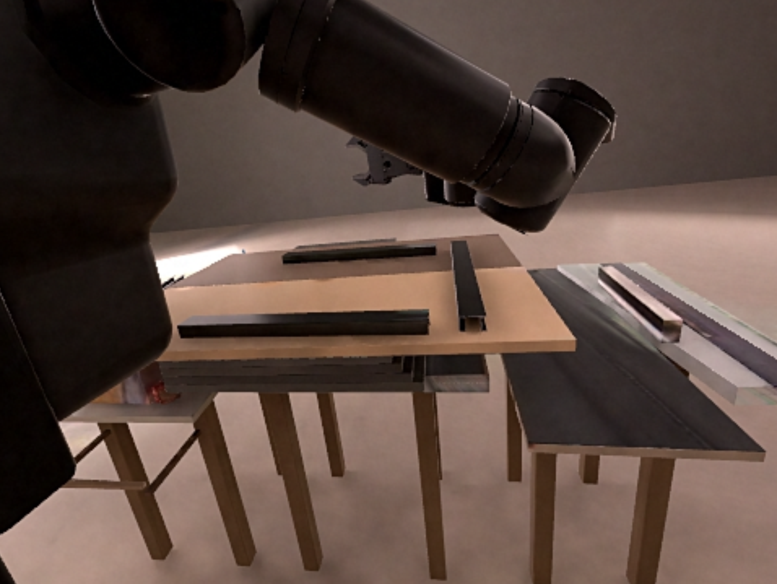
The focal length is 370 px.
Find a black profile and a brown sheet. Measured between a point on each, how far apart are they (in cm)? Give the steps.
Black profile: pixel (465, 306), depth ≈ 54.2 cm
Brown sheet: pixel (488, 246), depth ≈ 92.4 cm
Gap in the image plane ≈ 18.9 cm
Depth gap = 92.4 - 54.2 = 38.2 cm
Total distance = √(gap in the image plane² + depth gap²) = √(18.9² + 38.2²) = 42.6 cm
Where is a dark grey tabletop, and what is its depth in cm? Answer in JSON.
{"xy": [561, 400], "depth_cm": 64.6}
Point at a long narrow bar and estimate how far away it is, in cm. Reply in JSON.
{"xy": [667, 332], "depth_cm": 73.9}
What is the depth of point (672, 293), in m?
0.955
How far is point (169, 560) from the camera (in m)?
1.238
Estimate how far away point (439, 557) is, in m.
1.060
